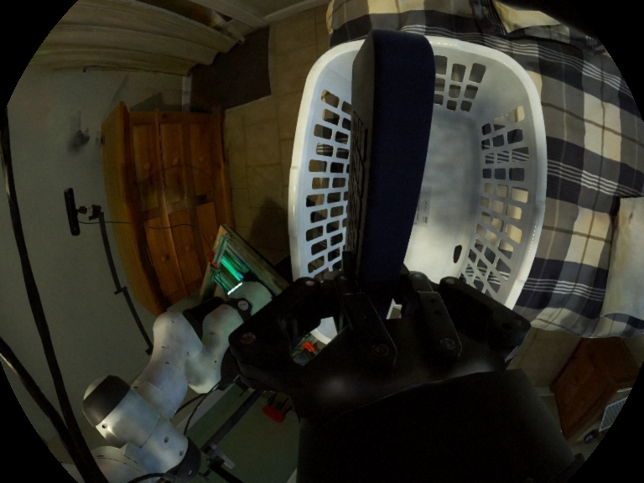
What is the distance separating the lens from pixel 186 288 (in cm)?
145.2

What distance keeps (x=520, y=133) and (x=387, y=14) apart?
0.442 meters

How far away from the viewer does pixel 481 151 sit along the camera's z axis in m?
0.429

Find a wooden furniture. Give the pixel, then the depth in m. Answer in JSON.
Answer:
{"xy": [203, 182], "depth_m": 1.479}

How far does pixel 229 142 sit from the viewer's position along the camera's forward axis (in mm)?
1609

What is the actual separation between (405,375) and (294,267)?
393mm

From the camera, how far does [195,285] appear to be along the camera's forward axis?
152.8 cm

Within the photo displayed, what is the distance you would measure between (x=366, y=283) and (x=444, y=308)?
4.9 cm

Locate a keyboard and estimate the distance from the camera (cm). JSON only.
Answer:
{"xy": [381, 197], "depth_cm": 9.7}

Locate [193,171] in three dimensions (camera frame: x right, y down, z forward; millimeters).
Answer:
(-866, -471, 1384)

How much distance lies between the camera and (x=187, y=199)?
4.556 feet

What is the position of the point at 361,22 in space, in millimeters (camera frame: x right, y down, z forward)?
(103, -564, 417)

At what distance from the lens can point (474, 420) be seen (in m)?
0.027

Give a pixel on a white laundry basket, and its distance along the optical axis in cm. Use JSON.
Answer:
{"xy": [464, 190], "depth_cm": 49.5}

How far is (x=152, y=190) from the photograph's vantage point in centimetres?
112.8

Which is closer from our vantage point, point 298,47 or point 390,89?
point 390,89

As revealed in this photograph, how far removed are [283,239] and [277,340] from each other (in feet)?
5.277

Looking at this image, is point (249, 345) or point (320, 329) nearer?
point (249, 345)

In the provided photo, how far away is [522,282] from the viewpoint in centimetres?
27.3

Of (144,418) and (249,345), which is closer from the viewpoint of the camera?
(249,345)
